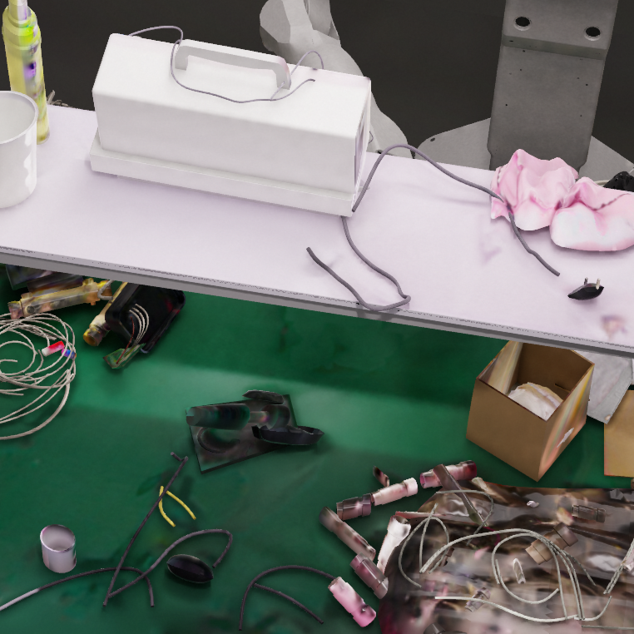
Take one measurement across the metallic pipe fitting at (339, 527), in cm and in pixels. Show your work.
Real span ~ 11.0 cm
Endpoints: (320, 511), (373, 558)
Span in pixels = sqrt((373 - 320)**2 + (558 - 511)**2) = 71 px
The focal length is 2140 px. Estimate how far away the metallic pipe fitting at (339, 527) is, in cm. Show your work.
Depth = focal length * real span / span in pixels = 2140 * 11.0 / 71 = 331.5 cm
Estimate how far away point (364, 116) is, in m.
3.017
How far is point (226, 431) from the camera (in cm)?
343.3
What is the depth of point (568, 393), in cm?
334.0
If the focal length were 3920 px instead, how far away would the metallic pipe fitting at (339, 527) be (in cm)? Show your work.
Depth = focal length * real span / span in pixels = 3920 * 11.0 / 71 = 607.3 cm
